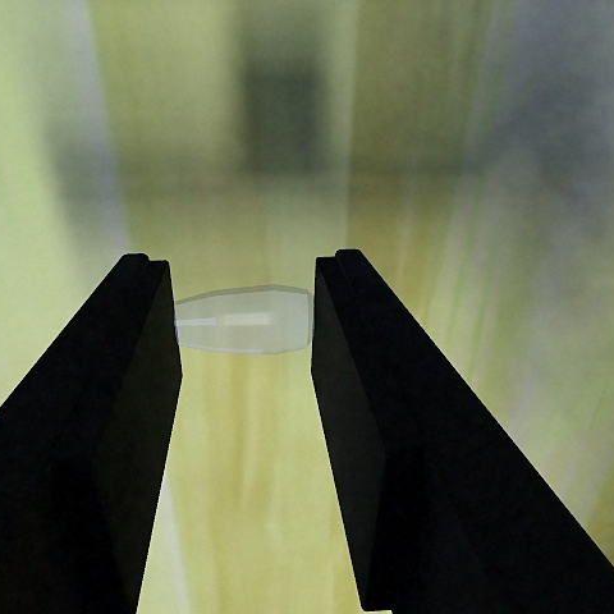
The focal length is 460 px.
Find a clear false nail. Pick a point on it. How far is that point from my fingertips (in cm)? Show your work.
Where the fingertips would meet: at (245, 319), depth ≈ 7.6 cm
Clear false nail: at (238, 316), depth ≈ 7.2 cm
Forward = object depth - fingertip depth = 7.2 - 7.6 = -0.4 cm
Right of the fingertips ≈ -0.1 cm
Down from the fingertips ≈ -0.1 cm
Straight-line distance = sqrt(forward^2 + right^2 + down^2) = sqrt((-0.4)^2 + (-0.1)^2 + (-0.1)^2) = 0.4 cm
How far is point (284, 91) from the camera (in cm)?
14.7
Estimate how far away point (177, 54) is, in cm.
14.2
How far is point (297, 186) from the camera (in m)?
0.161
